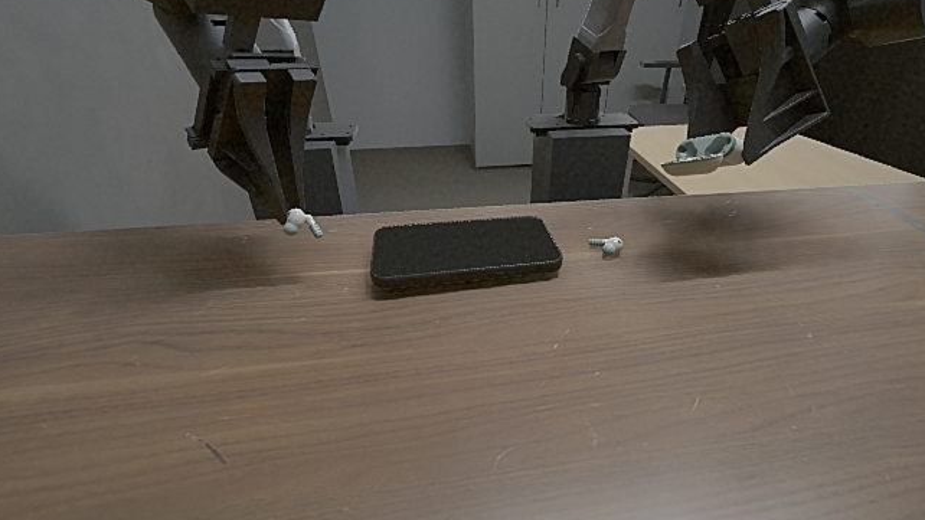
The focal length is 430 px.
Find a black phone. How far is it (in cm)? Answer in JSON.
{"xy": [409, 248], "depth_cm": 39.9}
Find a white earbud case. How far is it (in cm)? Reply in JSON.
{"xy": [698, 156], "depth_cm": 38.3}
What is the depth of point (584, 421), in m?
0.268
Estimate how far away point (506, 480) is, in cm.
23.7
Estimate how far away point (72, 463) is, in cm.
24.3
